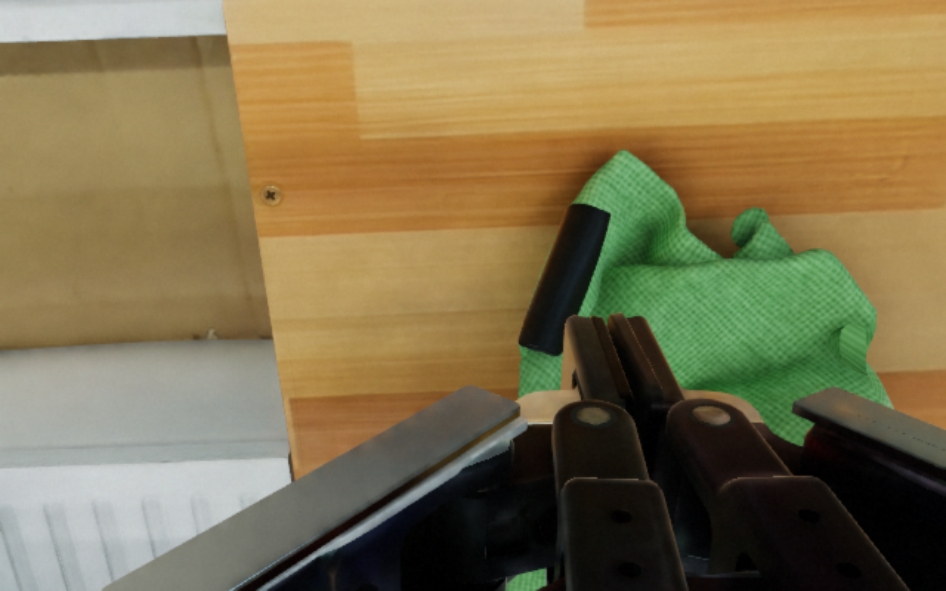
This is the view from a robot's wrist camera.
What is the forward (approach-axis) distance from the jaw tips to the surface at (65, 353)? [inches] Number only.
8.5

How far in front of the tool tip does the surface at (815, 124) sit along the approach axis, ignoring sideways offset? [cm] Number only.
11.5

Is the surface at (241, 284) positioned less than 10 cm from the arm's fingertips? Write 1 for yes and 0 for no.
0

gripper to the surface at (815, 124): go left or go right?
right

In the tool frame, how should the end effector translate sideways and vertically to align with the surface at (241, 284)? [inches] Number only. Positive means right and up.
-4.9, -2.7

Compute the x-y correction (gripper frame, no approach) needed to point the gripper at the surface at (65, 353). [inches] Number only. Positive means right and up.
-8.2, -4.0

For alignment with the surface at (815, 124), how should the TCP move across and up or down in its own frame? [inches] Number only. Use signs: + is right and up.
3.3, 0.9

